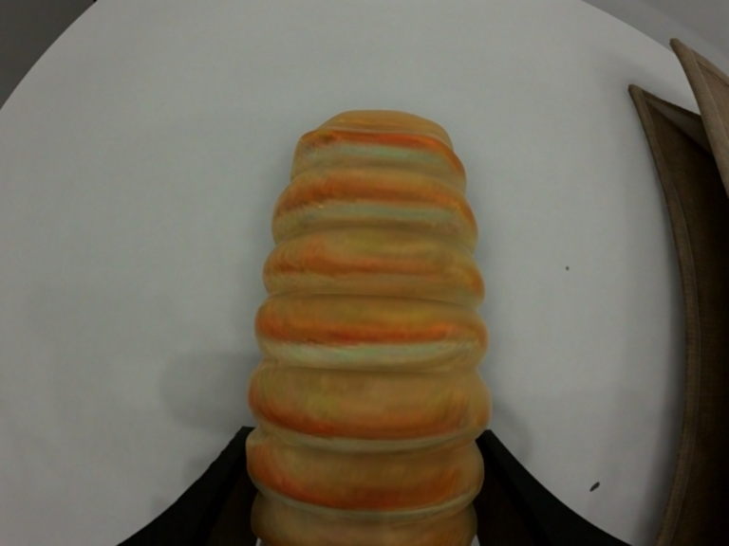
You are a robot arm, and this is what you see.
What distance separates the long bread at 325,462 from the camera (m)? 0.064
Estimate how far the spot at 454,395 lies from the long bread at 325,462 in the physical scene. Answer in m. 0.032
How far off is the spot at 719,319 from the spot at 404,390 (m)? 0.165
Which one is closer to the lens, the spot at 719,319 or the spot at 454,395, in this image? spot at 454,395
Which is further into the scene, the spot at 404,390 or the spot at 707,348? spot at 707,348
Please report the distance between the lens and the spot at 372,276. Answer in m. 0.074
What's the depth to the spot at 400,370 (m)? 0.071
